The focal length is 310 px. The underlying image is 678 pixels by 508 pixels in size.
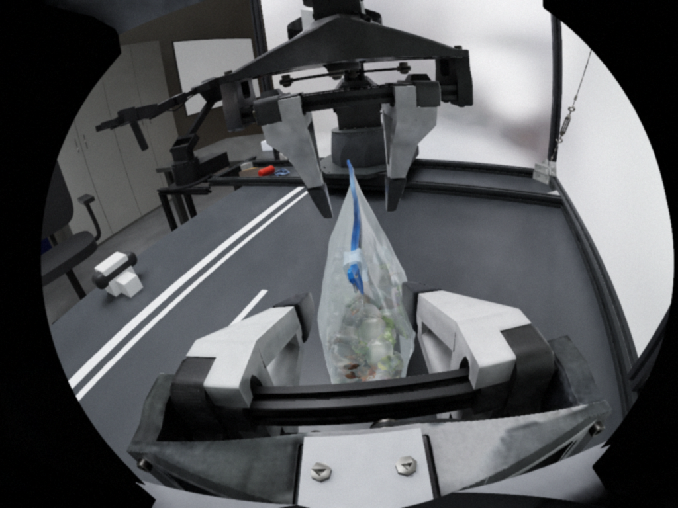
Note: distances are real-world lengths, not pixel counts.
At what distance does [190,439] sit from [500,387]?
0.108 meters

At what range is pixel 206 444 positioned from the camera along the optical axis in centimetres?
6.7

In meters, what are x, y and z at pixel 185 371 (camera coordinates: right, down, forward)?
(-0.049, 0.038, 0.088)

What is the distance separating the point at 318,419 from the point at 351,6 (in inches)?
8.01

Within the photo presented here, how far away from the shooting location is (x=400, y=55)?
0.144m

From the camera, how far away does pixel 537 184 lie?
1.964ft

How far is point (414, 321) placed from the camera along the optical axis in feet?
0.492

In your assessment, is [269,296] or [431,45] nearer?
[431,45]

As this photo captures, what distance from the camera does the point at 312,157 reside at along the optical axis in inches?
7.47

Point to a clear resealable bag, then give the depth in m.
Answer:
[378,333], 0.188 m

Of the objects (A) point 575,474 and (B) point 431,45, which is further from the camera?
(B) point 431,45

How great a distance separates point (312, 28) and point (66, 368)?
1.509 feet

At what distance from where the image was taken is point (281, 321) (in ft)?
0.415

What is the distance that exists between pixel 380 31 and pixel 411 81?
37 mm

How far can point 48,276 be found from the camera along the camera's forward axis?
1128mm

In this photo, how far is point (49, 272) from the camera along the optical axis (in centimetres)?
112.8

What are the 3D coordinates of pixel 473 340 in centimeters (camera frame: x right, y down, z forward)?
(4.0, 2.6, 8.5)

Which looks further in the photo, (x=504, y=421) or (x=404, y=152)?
(x=404, y=152)
